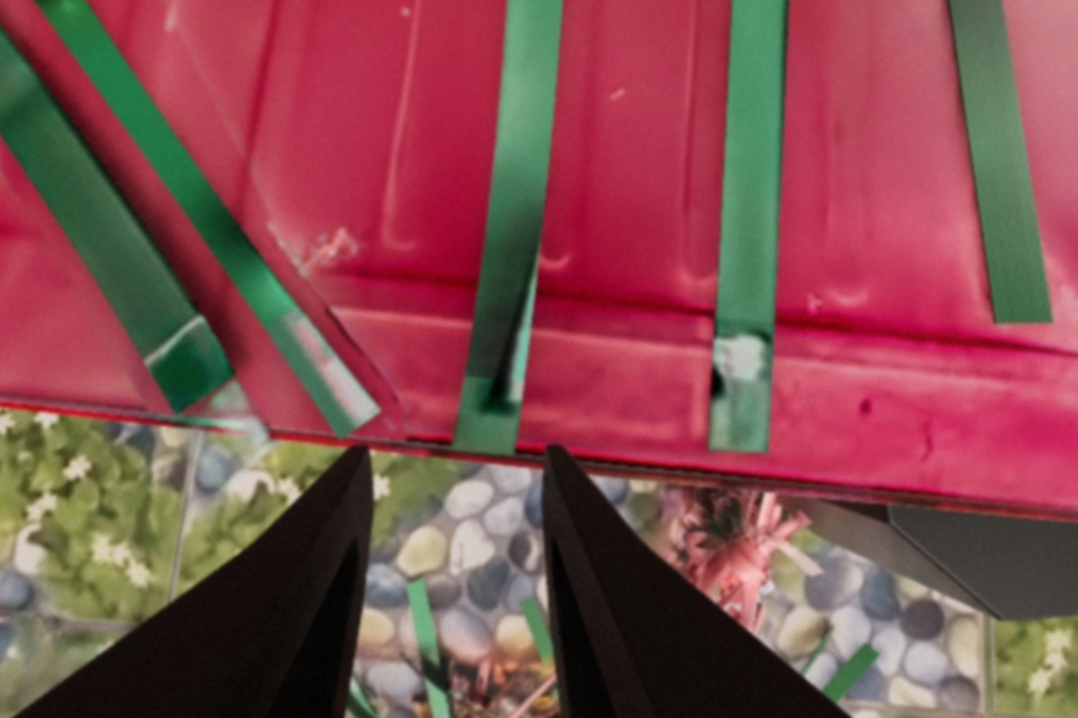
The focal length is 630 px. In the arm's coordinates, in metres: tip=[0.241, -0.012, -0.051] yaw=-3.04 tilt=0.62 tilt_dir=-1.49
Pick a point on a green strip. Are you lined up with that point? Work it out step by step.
Green strip: pixel (525, 197)
Where the gripper would land if it went straight down: (460, 443)
Offset right in the image ≈ 0.016 m
Offset up in the image ≈ 0.063 m
Image right, in the arm's axes = (cos(yaw), sin(yaw)) = (cos(-3.04), sin(-3.04)) = (-0.995, -0.101)
Image up, in the arm's axes = (-sin(yaw), cos(yaw)) = (0.101, -0.995)
Move = offset right × image right + offset up × image up = 0.016 × (-0.995, -0.101) + 0.063 × (0.101, -0.995) = (-0.010, -0.064) m
Target = tip + move = (0.241, -0.012) + (-0.010, -0.064) = (0.231, -0.076) m
Length of the move = √((-0.010)² + (-0.064)²) = 0.065 m
Lined up (within 0.02 m)? 0.065 ≥ 0.02, so no
